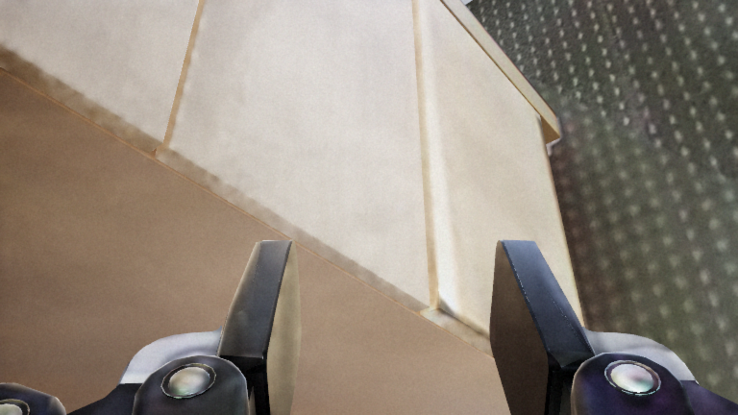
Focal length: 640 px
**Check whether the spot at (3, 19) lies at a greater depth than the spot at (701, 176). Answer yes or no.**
no

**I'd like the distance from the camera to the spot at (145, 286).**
Roughly 42.9cm.

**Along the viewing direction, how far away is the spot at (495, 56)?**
That's 79.8cm.

